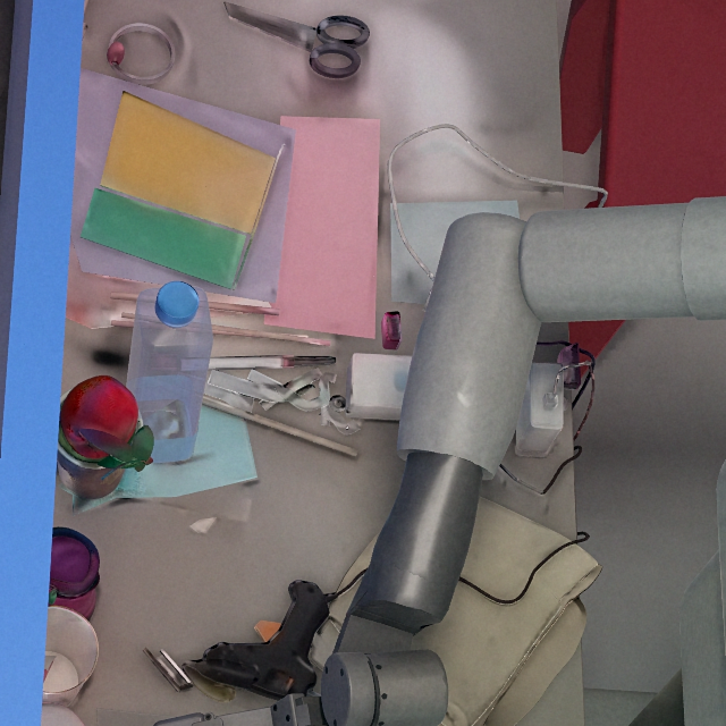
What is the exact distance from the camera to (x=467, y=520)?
1812 mm

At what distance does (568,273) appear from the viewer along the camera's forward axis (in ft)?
5.96

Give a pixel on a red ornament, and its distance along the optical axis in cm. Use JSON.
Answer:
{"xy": [99, 419], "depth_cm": 204.1}

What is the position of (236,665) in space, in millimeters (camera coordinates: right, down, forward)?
(-107, 255, 2092)

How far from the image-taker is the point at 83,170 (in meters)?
2.29

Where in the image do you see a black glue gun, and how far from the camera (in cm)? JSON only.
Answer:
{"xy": [250, 663], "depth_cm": 209.8}

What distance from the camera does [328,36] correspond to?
94.22 inches

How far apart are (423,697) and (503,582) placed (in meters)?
0.40

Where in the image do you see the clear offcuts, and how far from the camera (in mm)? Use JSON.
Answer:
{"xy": [294, 389], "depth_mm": 2227}

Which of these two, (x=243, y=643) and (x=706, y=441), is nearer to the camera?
(x=243, y=643)

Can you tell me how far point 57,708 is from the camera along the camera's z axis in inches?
79.48

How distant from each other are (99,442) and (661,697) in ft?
1.65

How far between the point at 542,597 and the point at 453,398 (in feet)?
1.36

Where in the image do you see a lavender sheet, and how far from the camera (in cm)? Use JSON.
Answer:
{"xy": [256, 270], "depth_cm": 227.7}

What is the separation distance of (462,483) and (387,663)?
141 mm

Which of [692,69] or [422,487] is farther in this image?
[692,69]

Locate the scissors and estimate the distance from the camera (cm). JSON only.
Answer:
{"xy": [261, 19], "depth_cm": 239.3}

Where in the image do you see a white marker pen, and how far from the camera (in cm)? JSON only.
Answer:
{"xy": [228, 365], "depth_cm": 221.9}

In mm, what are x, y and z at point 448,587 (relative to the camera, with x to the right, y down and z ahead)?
(62, 163, 1806)

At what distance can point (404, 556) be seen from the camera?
179.7cm

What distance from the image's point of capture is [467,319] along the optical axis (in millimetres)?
1827

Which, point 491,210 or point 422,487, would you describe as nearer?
point 422,487

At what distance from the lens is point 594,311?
1.83 m
